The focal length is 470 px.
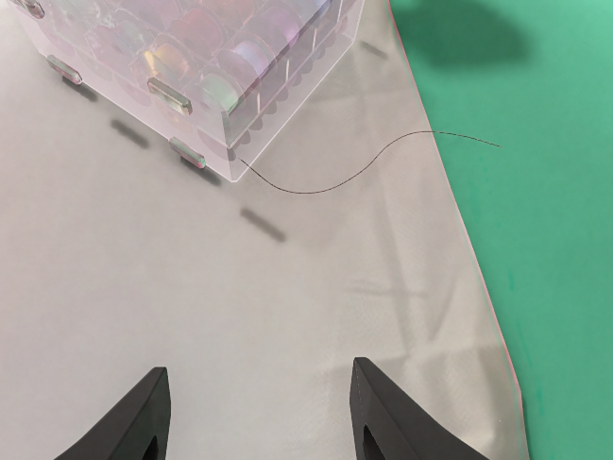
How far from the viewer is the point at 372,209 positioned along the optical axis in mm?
205

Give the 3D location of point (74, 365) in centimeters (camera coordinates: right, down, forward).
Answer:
(-8.8, 5.1, 17.3)

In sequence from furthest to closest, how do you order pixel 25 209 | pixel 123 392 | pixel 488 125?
pixel 488 125
pixel 25 209
pixel 123 392

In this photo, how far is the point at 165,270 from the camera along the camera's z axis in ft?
0.62

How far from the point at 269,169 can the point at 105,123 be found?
0.08 meters

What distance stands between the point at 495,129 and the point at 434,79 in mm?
37

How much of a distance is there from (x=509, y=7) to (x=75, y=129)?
0.23 meters

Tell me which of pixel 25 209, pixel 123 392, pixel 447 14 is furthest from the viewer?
pixel 447 14

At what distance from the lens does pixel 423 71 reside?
235 millimetres

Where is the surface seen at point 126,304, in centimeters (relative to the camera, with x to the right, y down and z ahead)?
(-7.1, 2.9, 18.2)

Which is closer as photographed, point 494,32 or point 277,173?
point 277,173

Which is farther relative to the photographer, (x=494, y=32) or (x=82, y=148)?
(x=494, y=32)

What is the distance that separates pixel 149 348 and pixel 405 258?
0.355 feet

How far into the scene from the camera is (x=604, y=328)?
0.20m

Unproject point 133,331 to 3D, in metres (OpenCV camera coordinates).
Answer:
(-0.067, 0.039, 0.179)

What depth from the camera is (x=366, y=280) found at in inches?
7.60

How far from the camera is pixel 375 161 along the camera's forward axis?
0.21 m

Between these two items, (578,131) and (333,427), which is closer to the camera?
(333,427)

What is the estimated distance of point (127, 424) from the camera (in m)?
0.08

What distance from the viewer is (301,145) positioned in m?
0.21

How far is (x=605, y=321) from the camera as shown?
0.651ft

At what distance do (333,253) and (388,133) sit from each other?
0.06m

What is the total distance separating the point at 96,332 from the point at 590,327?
7.70 inches
